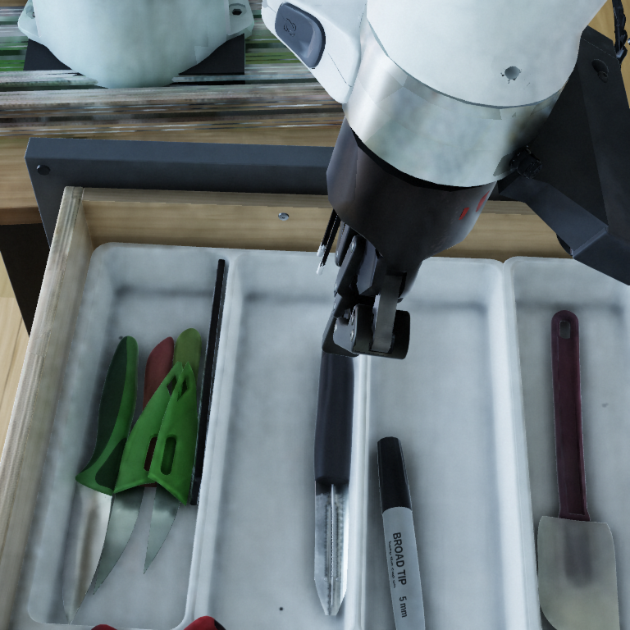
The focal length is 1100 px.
- What is the depth value of the dark red handled spatula @ column 583, row 565? Round it.
- Approximately 66 centimeters
- Compute the depth of the green handled paring knife @ column 162, row 504 in camera coordinates. Round it.
- Approximately 69 centimeters
- Depth of the black handled utensil @ column 338, row 367 from the viewer? Round it.
- Approximately 73 centimeters
- how far away is the green knife cover @ column 152, row 417 from the camera in this shot
Round it.
- Approximately 72 centimeters
